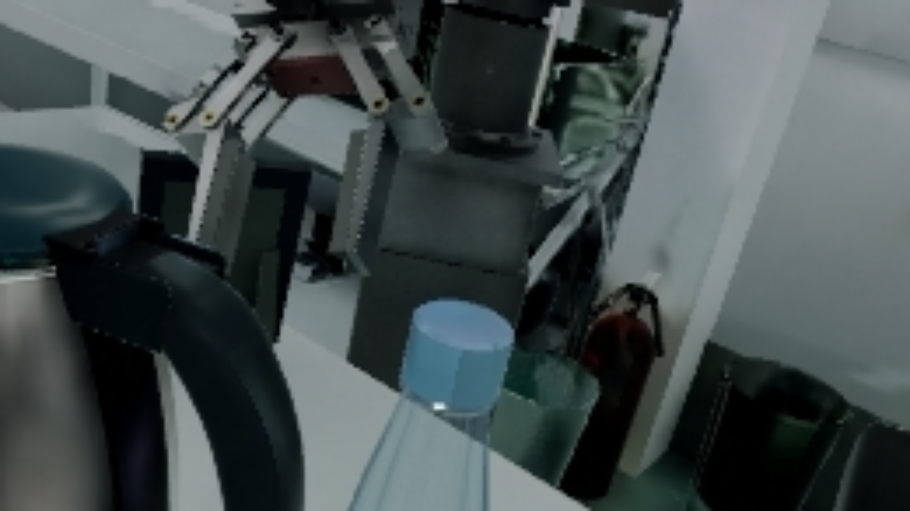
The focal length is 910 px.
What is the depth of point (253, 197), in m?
0.630
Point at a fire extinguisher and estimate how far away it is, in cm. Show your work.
Position in the image: (624, 358)
Endpoints: (581, 496), (644, 277)
Size in pixels = √((644 - 581)² + (496 - 277)²) = 228 px
True size ≈ 49.4 cm
Depth = focal length × true size / size in pixels = 910 × 49.4 / 228 = 197.2 cm
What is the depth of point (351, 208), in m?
0.381
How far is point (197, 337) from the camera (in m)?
0.298
